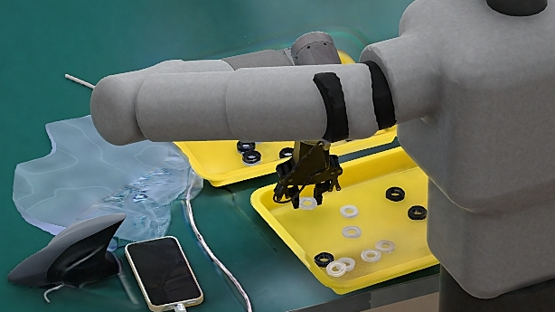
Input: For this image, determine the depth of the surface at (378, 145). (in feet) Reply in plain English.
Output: The estimated depth of the surface at (378, 145) from the camera is 11.8 ft.
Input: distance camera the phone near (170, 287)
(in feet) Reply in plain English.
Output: From the lens, the phone near (170, 287) is about 10.8 ft away.
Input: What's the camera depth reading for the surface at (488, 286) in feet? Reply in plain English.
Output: From where the picture was taken, the surface at (488, 286) is about 10.1 ft away.
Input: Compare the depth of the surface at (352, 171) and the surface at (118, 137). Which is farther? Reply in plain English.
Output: Measured from the camera, the farther of the surface at (352, 171) and the surface at (118, 137) is the surface at (352, 171).
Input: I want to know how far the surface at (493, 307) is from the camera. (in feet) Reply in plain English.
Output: The estimated depth of the surface at (493, 307) from the camera is 10.2 ft.
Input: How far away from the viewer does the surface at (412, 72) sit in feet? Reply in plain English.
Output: From where the picture was taken, the surface at (412, 72) is about 9.5 ft away.
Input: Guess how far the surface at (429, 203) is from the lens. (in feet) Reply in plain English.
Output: The range from the camera to the surface at (429, 203) is 10.2 ft.
